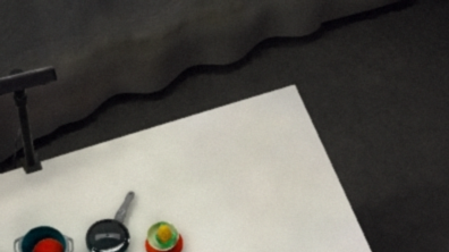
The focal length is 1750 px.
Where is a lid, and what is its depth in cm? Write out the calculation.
Location: (102, 245)
Edge pixels: (85, 238), (130, 238)
Size in the image = 130 - 85 = 45 px
Real size ≈ 11.5 cm
Depth = focal length * real size / size in the image = 1750 * 11.5 / 45 = 447.2 cm
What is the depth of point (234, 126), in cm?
468.0
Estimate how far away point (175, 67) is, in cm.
548.8
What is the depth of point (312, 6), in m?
5.507
